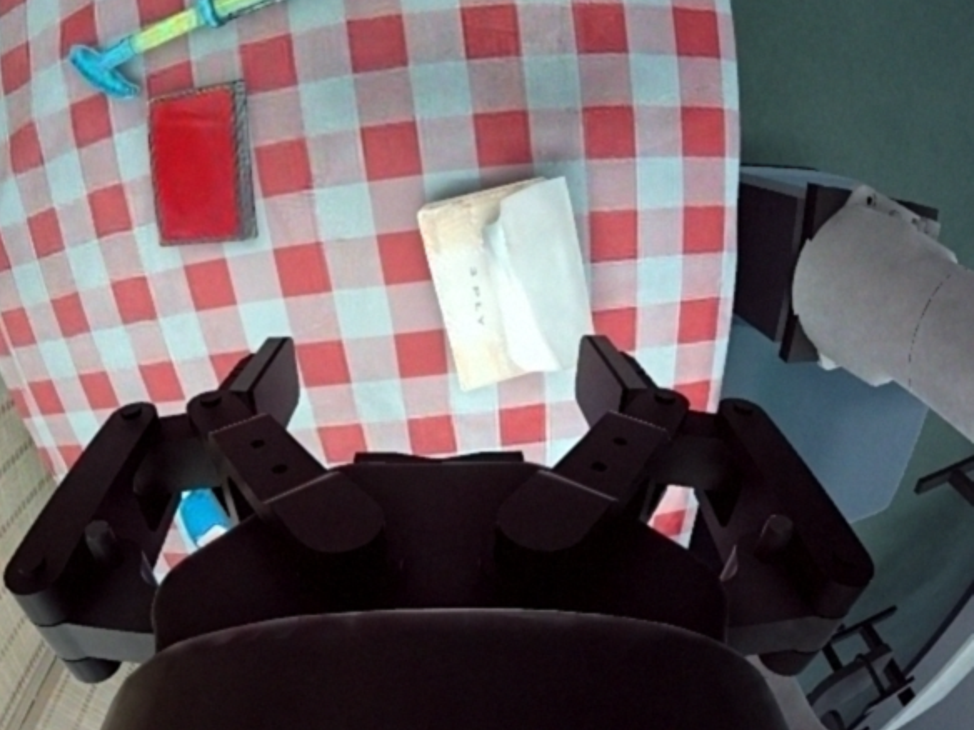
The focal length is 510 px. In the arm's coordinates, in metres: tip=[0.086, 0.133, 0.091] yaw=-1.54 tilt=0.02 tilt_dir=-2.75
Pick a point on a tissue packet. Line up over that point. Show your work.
Tissue packet: at (487, 354)
Where the gripper would land: (433, 235)
Error right in the picture: about 0.037 m
Error up in the picture: about -0.087 m
Picture right, in the arm's axes = (cos(yaw), sin(yaw)) = (cos(-1.54), sin(-1.54)) = (0.031, -1.000)
Picture up, in the arm's axes = (-sin(yaw), cos(yaw)) = (1.000, 0.031)
Move = error right * picture right + error up * picture up = 0.037 * (0.031, -1.000) + (-0.087) * (1.000, 0.031) = (-0.086, -0.040) m
Goal = tip + move = (0.086, 0.133) + (-0.086, -0.040) = (0.000, 0.093) m
Length of the move = sqrt((-0.086)^2 + (-0.040)^2) = 0.095 m
Lined up before moving (within 0.02 m)? 0.095 >= 0.02, so no
